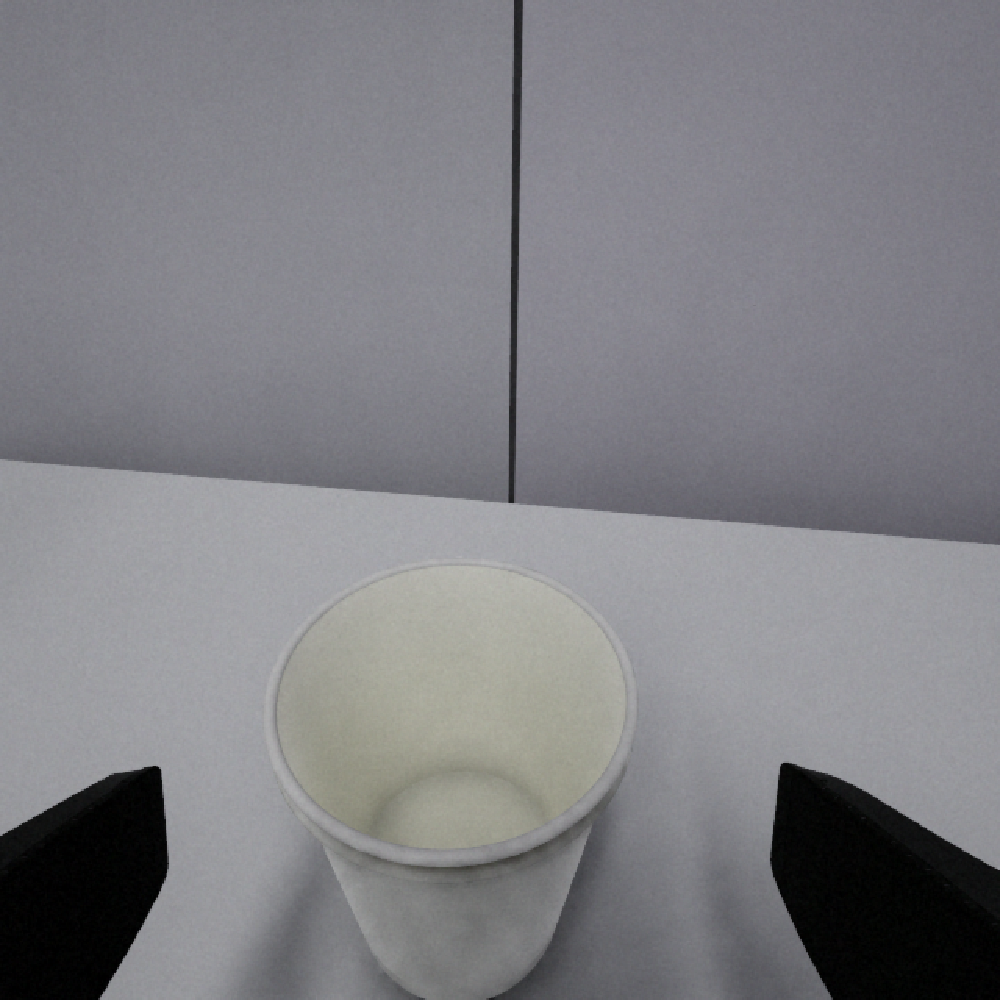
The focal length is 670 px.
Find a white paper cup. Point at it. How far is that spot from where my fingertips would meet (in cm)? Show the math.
Where the fingertips would meet: pixel (473, 817), depth: about 10.9 cm
White paper cup: pixel (458, 763), depth: about 19.7 cm
Ahead = object depth - fingertip depth = 19.7 - 10.9 = 8.8 cm
Right of the fingertips: about -0.8 cm
Down from the fingertips: about 2.6 cm
Distance = sqrt(ahead^2 + right^2 + down^2) = sqrt(8.8^2 + (-0.8)^2 + 2.6^2) = 9.2 cm
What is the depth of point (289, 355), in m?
0.35
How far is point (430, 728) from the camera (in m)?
0.19
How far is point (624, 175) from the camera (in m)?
0.29
